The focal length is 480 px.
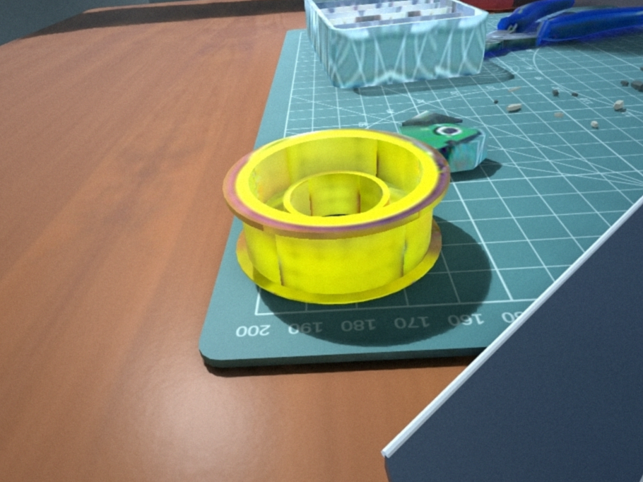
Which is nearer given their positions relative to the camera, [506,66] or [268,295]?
[268,295]

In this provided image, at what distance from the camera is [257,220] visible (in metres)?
0.092

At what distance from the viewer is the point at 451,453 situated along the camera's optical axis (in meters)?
0.066

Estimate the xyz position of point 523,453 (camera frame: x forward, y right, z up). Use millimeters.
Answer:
(65, 27, -29)

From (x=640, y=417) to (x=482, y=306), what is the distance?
0.102 ft

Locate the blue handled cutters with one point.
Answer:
[511, 32]

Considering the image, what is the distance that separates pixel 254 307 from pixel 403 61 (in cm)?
15.4

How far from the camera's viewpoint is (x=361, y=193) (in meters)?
0.119

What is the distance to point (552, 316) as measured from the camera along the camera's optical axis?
86 mm

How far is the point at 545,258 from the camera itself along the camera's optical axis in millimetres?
104

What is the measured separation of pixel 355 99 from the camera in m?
0.202

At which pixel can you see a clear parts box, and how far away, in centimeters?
(403, 28), 20.3 centimeters

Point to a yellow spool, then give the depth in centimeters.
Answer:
(307, 259), 9.4 centimeters

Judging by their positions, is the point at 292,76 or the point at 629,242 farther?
the point at 292,76

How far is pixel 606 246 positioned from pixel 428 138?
0.190 feet

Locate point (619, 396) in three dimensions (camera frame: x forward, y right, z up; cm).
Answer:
(7.1, 4.4, -2.3)

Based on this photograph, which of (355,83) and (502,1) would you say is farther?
(502,1)

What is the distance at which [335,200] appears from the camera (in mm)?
123

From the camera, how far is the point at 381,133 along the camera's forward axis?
0.123m
